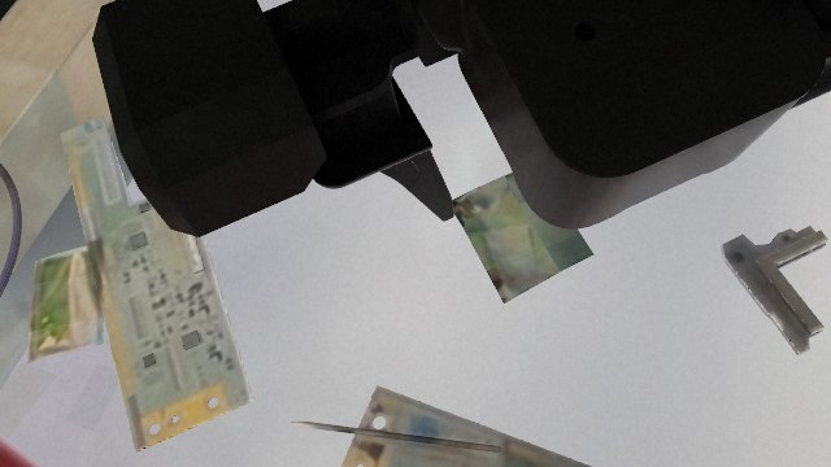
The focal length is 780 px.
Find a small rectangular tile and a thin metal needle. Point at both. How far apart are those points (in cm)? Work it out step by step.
Small rectangular tile: pixel (73, 287), depth ≈ 30.1 cm
Thin metal needle: pixel (318, 426), depth ≈ 26.1 cm
Gap across the image ≈ 10.8 cm
Depth gap = 30.1 - 26.1 = 4.0 cm
Distance = sqrt(gap across the image^2 + depth gap^2) = sqrt(10.8^2 + 4.0^2) = 11.5 cm
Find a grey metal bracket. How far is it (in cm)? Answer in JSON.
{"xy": [800, 318], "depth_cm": 25.4}
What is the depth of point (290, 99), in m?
0.161
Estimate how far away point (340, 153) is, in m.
0.186
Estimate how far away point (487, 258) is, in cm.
28.3
